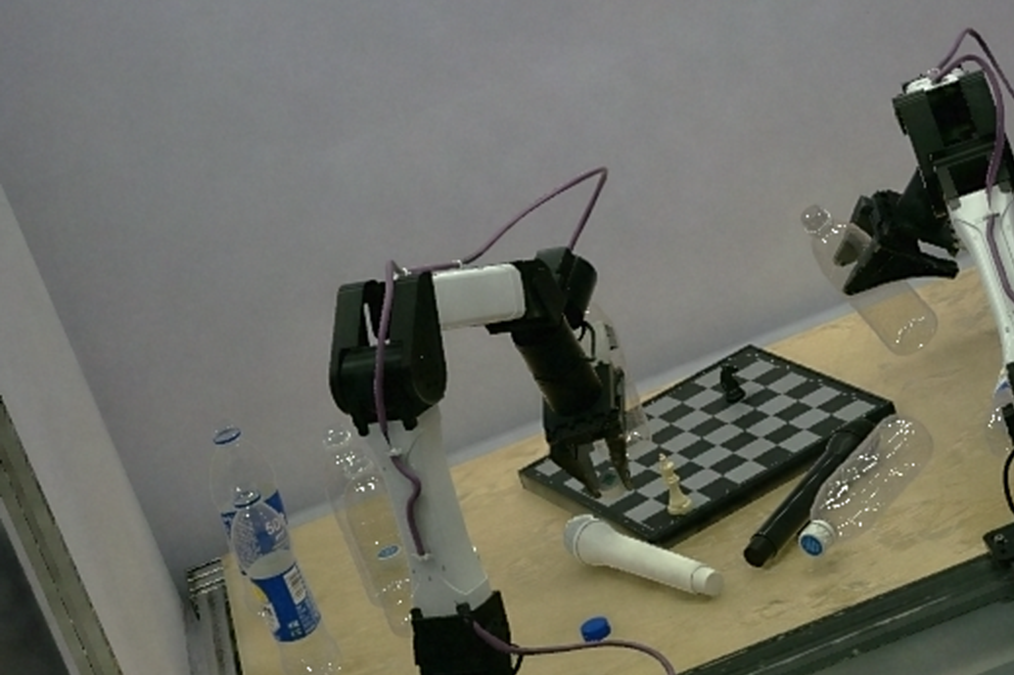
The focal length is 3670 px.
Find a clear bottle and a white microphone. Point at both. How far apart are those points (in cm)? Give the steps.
Clear bottle: pixel (302, 619), depth ≈ 373.6 cm
White microphone: pixel (688, 574), depth ≈ 366.9 cm
Difference across the image ≈ 39.4 cm
Depth difference = 373.6 - 366.9 = 6.7 cm
Total distance = sqrt(difference across the image^2 + depth difference^2) = sqrt(39.4^2 + 6.7^2) = 40.0 cm
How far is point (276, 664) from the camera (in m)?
3.86
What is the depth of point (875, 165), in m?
4.21
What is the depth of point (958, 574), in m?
3.53
